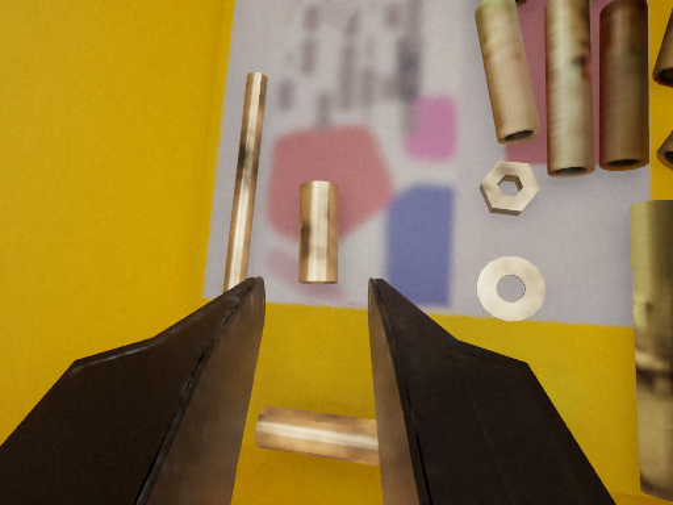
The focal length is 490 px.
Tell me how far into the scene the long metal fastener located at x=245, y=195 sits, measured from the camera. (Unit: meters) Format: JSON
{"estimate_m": 0.108}
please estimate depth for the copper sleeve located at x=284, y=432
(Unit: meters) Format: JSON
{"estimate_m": 0.096}
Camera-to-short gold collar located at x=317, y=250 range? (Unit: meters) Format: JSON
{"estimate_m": 0.100}
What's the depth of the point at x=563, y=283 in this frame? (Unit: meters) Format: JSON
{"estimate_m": 0.097}
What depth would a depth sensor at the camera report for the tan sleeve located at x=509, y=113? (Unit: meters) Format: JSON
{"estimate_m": 0.097}
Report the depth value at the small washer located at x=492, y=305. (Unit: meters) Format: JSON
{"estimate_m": 0.098}
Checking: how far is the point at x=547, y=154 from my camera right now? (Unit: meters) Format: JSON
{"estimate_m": 0.098}
